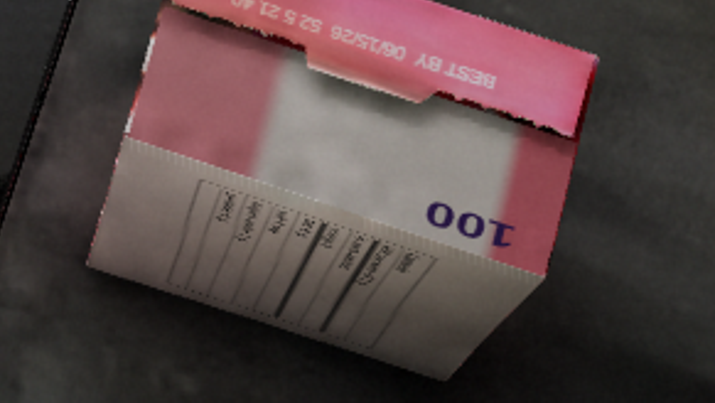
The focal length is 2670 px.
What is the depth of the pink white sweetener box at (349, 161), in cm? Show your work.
Actual size ≈ 12.1 cm
Endpoints: (135, 92), (557, 228)
Size in the image = √((557 - 135)² + (228 - 92)²) = 443 px
Depth = focal length × actual size / size in the image = 2670 × 12.1 / 443 = 72.9 cm
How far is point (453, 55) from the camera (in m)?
0.742
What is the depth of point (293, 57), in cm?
74.0
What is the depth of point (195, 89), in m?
0.734
